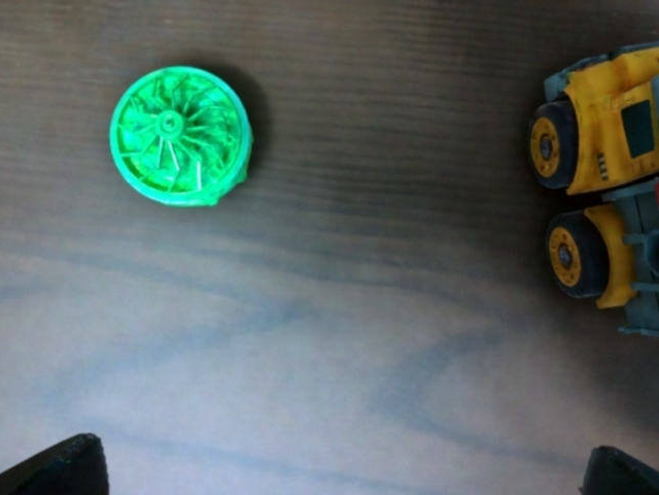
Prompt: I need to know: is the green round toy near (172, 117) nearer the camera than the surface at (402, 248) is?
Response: Yes.

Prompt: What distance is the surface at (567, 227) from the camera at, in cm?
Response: 18.4

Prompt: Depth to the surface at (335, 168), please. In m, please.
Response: 0.206

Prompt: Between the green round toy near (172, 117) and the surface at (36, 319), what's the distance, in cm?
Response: 10.2

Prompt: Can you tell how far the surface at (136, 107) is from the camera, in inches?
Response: 7.0

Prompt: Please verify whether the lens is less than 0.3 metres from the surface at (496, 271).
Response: Yes.

